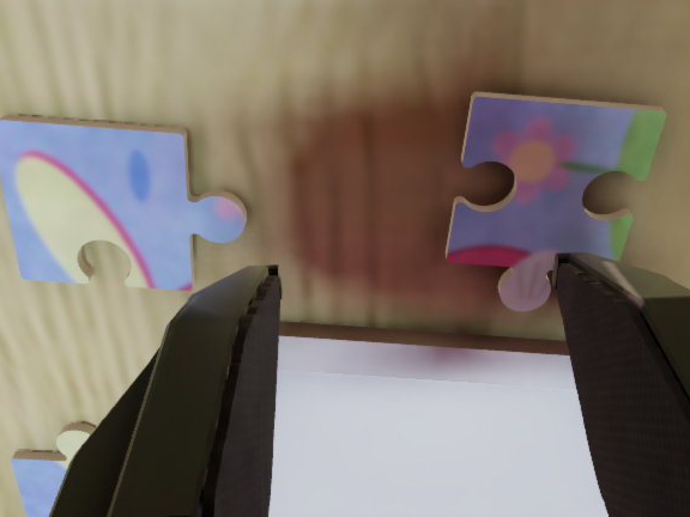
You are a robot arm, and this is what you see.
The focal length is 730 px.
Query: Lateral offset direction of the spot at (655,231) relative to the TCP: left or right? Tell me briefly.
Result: It's right for the spot at (655,231).
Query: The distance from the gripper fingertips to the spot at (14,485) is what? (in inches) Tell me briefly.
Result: Estimated at 4.4 inches.
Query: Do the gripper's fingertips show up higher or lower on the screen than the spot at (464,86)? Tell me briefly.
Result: In the camera image, the gripper's fingertips appear lower than the spot at (464,86).
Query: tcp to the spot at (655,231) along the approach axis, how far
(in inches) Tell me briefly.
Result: About 0.7 inches along the axis.
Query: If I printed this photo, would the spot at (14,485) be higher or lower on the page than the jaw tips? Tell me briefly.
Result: In the photo, the spot at (14,485) appears lower than the jaw tips.
